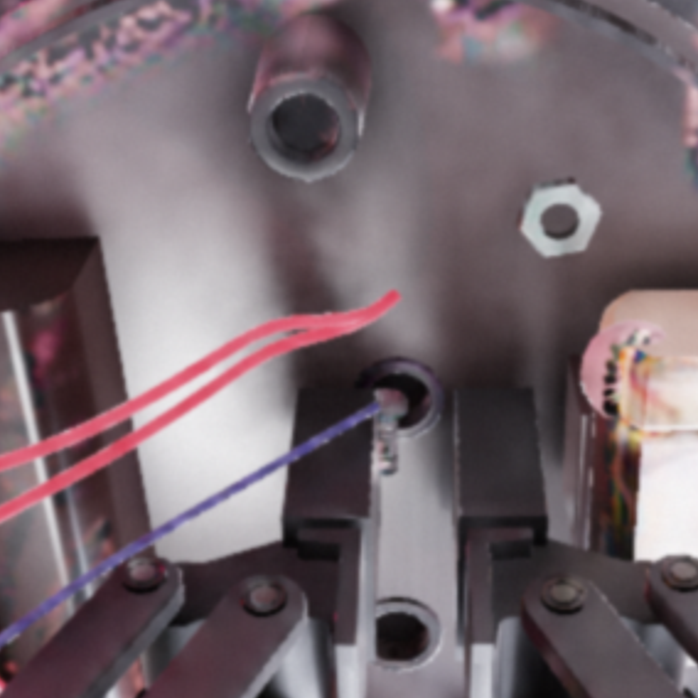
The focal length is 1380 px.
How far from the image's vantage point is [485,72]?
0.402 ft

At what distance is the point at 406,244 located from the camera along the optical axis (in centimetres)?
13.1

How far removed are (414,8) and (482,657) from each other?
0.182 feet

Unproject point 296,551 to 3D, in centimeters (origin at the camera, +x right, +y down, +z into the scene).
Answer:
(-0.5, 1.8, 12.2)

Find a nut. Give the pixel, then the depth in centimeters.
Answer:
(571, 185), 12.6 centimeters

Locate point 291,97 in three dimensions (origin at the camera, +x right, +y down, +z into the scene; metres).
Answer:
(-0.005, -0.020, 0.111)

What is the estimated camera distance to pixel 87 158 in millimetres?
128

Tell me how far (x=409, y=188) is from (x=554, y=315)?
0.02m

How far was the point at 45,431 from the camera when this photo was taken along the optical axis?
0.12m

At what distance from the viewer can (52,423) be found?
0.12 meters

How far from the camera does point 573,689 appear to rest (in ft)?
0.34

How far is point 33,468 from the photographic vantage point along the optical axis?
0.416 ft

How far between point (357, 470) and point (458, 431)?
0.01m

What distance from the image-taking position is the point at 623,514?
0.406 ft

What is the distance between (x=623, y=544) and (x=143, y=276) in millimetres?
52
